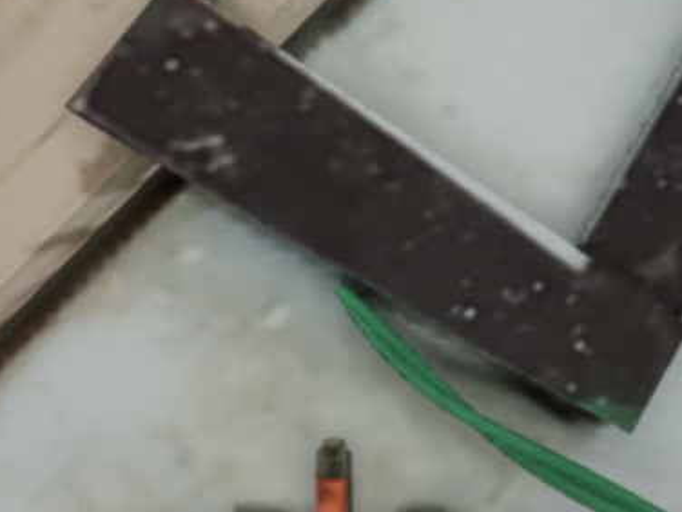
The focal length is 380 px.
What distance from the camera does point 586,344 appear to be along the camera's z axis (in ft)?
0.335

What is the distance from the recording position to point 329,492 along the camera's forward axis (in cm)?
10.5

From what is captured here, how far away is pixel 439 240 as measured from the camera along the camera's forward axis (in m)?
0.093

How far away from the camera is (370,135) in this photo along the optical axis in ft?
0.289

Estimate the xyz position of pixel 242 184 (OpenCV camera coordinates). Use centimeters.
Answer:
(-2.3, -1.6, 8.3)

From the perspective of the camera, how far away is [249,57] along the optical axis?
8.2cm

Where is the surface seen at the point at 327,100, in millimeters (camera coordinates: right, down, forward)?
(-4, -36, 86)

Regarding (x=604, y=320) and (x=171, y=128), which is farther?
(x=604, y=320)

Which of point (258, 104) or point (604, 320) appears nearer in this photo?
point (258, 104)

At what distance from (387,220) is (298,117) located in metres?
0.031

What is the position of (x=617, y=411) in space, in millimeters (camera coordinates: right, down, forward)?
(70, 39, 105)

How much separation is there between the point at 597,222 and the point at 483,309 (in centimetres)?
4.6

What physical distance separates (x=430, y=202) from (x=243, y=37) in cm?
5.7

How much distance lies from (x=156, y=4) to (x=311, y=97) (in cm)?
3.8

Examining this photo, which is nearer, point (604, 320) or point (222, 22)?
point (222, 22)

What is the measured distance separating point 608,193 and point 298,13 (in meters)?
0.102

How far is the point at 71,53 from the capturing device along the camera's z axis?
0.091 meters

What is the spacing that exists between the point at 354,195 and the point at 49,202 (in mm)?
79

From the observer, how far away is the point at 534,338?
0.325ft

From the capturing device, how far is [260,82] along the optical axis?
3.24 inches

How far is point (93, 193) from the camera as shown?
0.092 m
